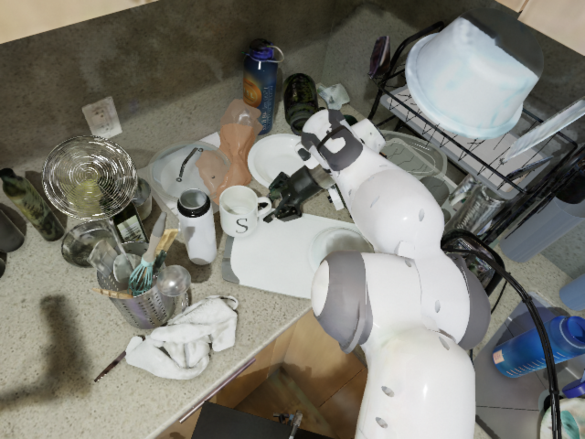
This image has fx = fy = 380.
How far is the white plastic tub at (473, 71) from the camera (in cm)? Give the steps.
True size ≈ 24.8 cm
Edge pixels: (442, 127), (502, 11)
Size in the image = √((502 - 442)² + (127 - 11)²) = 131 px
Distance = focal length · true size / size in the image = 380 · 24.8 / 131 = 71.9 cm
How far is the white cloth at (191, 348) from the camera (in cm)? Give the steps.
True size ≈ 12.8 cm
Edge pixels: (174, 317), (203, 370)
Size in the image = √((203 - 174)² + (370 - 317)²) = 60 px
Distance = focal length · true size / size in the image = 380 · 12.8 / 60 = 81.1 cm
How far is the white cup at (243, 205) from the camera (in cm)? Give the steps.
True size ≈ 13.3 cm
Edge pixels: (228, 235), (252, 189)
Size in the image = √((252 - 228)² + (235 - 189)²) = 52 px
Distance = focal length · true size / size in the image = 380 · 13.3 / 52 = 97.2 cm
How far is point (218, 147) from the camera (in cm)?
114.1
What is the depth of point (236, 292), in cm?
89.4
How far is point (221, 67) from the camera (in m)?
1.01
